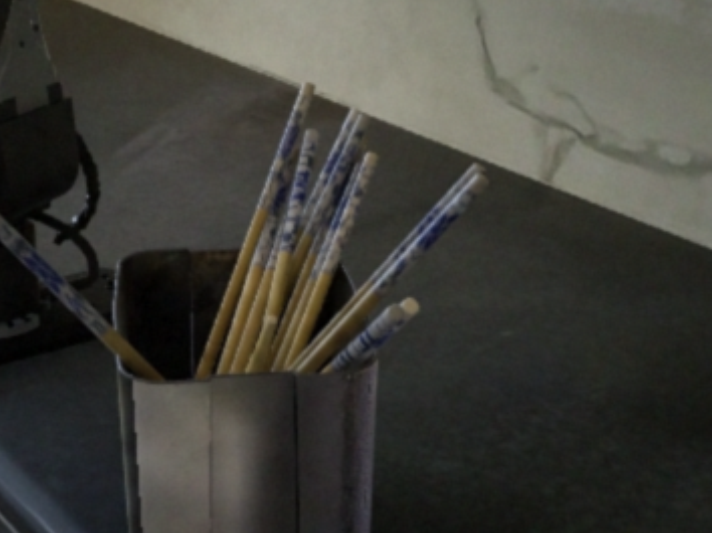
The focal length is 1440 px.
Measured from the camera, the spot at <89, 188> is 95.6 cm away.
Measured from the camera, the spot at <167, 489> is 60.9 cm away.
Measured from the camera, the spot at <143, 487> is 61.1 cm away.
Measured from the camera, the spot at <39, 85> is 83.2 cm away.
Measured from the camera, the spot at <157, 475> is 60.6 cm away.
